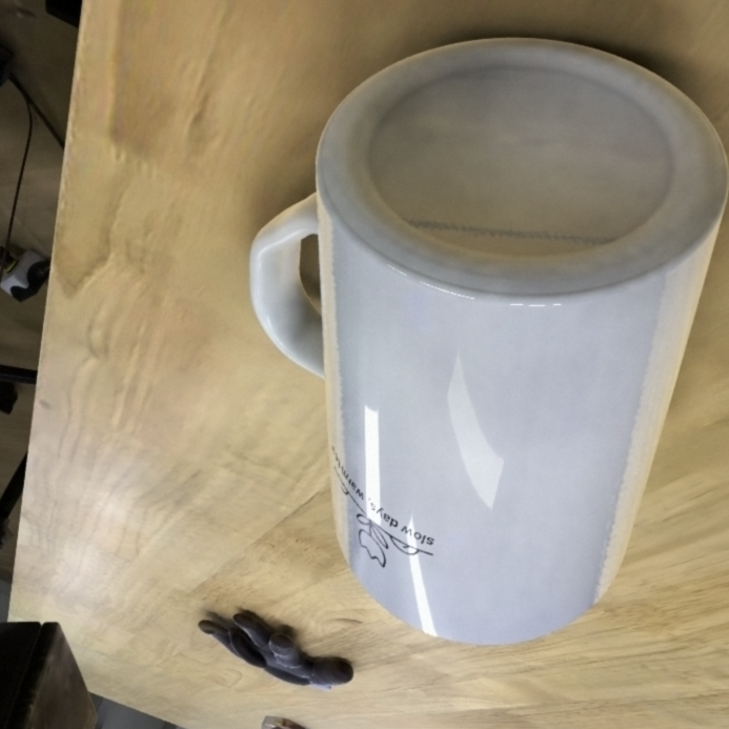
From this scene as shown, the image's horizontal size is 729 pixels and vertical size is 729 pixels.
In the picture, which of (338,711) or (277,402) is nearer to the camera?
(277,402)

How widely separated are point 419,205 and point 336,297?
2.3 centimetres

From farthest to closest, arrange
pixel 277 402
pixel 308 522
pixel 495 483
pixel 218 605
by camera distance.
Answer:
pixel 218 605 → pixel 308 522 → pixel 277 402 → pixel 495 483

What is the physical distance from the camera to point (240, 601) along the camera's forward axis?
611 millimetres

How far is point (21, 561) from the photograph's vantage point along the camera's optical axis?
0.733 metres

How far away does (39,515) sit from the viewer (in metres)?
0.582

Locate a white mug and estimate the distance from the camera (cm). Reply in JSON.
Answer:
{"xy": [522, 457], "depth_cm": 14.6}

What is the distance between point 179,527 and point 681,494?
12.46 inches

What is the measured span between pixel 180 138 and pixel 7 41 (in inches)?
44.83

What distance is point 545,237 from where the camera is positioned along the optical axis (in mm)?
125

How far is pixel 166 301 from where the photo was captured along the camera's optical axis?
0.929 ft

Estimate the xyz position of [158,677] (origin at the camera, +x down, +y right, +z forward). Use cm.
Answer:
(42.3, -27.8, 111.2)

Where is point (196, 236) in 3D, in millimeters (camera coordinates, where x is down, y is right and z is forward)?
(-39, -51, 246)

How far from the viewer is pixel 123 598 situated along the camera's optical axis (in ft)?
2.404

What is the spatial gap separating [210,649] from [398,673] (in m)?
0.243

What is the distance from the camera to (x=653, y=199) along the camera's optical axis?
12.9 centimetres

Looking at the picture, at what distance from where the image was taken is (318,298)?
254 millimetres

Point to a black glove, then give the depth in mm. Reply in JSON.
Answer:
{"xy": [277, 663], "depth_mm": 696}

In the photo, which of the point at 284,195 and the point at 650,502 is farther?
the point at 650,502
